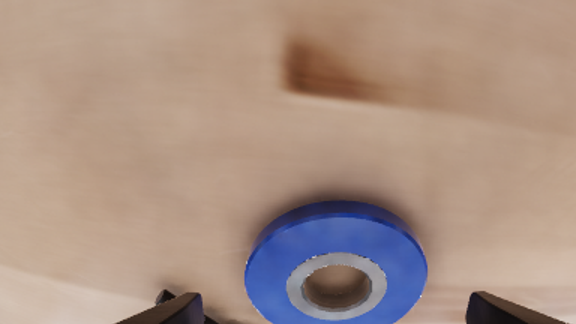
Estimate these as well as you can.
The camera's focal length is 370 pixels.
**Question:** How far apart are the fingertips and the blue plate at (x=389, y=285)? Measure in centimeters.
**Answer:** 2.6

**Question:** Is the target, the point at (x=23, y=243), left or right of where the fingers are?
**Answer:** left

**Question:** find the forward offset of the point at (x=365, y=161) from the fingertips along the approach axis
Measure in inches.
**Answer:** 0.5

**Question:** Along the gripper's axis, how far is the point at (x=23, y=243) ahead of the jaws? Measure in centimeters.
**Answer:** 2.6

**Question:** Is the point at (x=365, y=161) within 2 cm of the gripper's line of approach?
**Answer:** No

